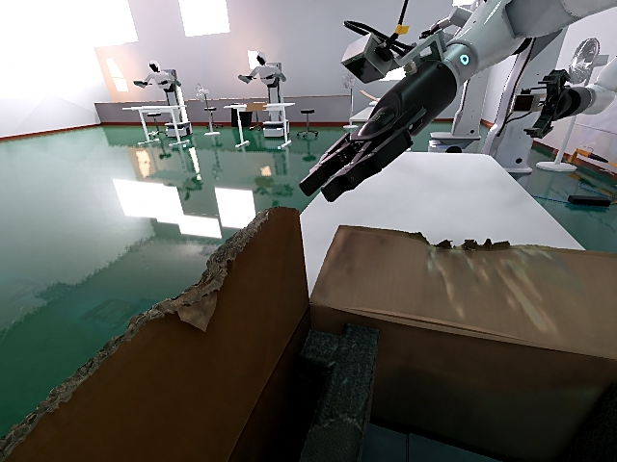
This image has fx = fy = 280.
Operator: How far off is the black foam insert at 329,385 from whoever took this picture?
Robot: It's about 10.7 inches away.
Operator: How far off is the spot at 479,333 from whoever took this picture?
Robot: It's about 11.7 inches away.
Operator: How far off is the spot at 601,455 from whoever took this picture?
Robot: It's about 10.7 inches away.
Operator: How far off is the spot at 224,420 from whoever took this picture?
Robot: It's about 7.9 inches away.
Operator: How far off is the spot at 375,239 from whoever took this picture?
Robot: It's about 16.3 inches away.
